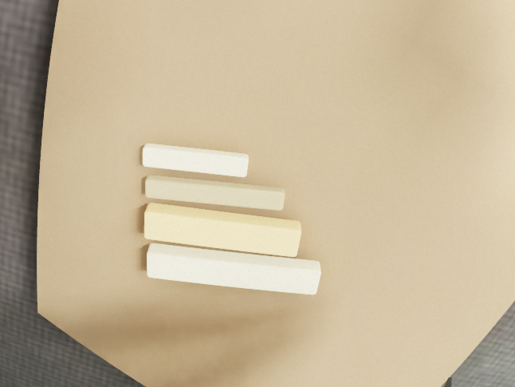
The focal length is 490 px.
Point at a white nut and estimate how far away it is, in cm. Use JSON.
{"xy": [261, 274], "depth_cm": 12.4}
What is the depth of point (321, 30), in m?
0.100
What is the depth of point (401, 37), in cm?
10.1
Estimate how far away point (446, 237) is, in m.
0.126
